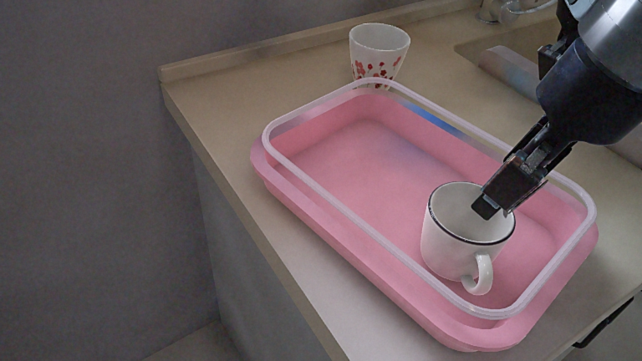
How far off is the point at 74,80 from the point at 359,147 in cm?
40.5

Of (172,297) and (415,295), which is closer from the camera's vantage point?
(415,295)

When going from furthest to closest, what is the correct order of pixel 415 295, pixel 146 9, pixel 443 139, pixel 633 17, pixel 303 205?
pixel 146 9 > pixel 443 139 > pixel 303 205 > pixel 415 295 > pixel 633 17

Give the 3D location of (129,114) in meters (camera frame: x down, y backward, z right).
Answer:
(-0.103, -0.710, -0.299)

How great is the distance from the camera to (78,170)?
2.348 ft

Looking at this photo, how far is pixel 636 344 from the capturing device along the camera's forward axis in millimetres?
1248

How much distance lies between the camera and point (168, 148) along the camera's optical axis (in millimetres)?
791

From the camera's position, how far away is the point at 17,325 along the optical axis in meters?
0.833

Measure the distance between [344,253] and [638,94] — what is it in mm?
282

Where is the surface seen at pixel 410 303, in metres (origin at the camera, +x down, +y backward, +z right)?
(0.107, -0.393, 0.078)

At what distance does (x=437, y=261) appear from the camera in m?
0.440

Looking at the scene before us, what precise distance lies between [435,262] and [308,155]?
222 mm

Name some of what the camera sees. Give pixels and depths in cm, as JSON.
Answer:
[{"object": "chrome tap", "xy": [494, 13], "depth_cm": 89.8}, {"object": "pink rectangular container", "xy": [340, 153], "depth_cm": 59.3}]

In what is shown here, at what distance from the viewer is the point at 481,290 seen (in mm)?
398

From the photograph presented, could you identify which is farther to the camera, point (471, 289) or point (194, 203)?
point (194, 203)

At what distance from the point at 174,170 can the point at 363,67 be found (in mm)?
396

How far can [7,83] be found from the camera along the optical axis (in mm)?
583

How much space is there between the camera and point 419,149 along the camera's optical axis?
609 millimetres
